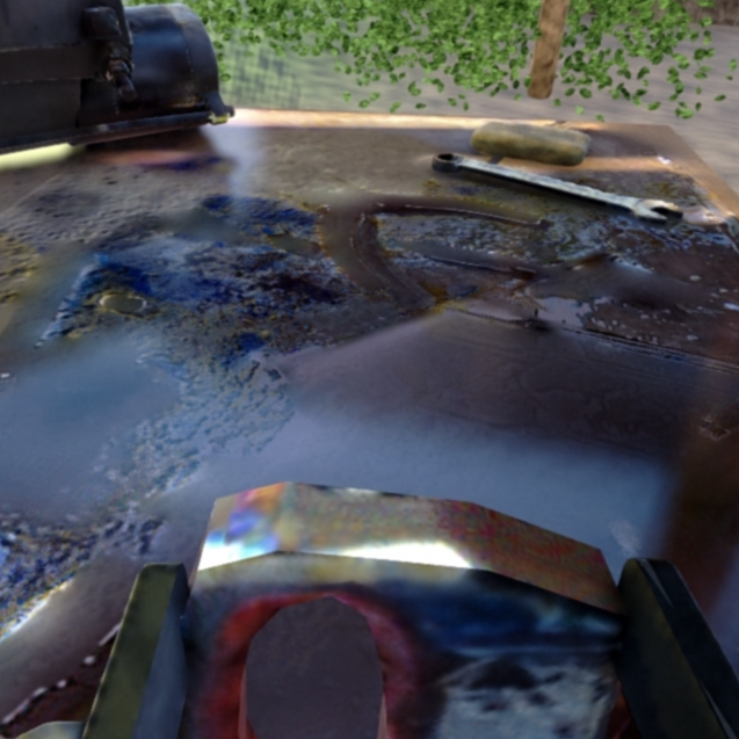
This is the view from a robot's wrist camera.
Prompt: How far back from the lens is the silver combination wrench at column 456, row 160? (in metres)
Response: ~0.604 metres.

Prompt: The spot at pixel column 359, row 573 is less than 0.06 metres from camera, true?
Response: No.

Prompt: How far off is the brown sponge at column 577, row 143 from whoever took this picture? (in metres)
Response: ~0.632 metres.

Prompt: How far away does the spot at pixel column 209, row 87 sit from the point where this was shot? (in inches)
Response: ~25.3 inches.

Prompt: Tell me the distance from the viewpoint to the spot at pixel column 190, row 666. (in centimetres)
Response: ~10.9 centimetres.

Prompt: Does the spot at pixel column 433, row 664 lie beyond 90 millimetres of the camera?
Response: Yes.

